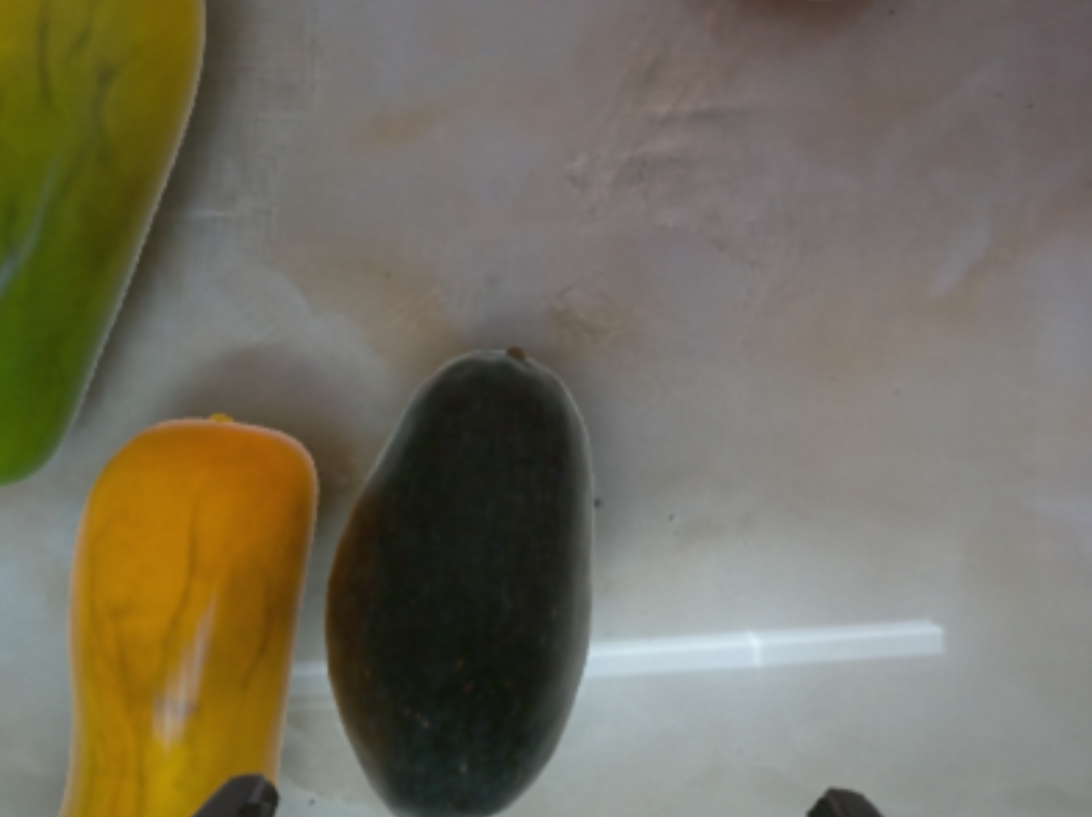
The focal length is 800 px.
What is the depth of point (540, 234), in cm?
17.4
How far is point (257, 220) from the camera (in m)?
0.176
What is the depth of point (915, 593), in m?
0.177
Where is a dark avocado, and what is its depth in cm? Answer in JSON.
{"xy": [473, 618], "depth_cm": 13.2}
